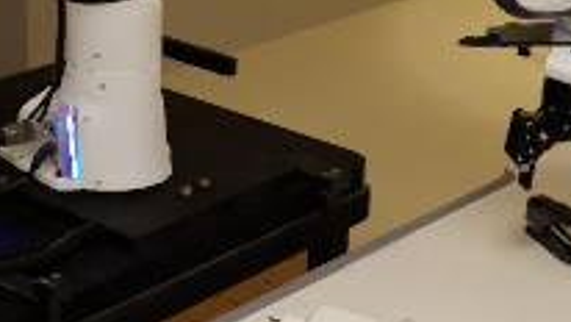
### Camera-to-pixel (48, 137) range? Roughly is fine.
184 cm.

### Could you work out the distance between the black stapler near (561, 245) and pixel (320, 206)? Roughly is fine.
31 cm.

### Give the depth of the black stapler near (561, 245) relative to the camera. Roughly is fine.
191 cm.

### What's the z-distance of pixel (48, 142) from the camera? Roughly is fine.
181 cm.

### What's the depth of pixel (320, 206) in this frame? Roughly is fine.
194 cm.

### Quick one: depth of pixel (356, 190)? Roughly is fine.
201 cm.

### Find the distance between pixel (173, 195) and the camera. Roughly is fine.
183 cm.

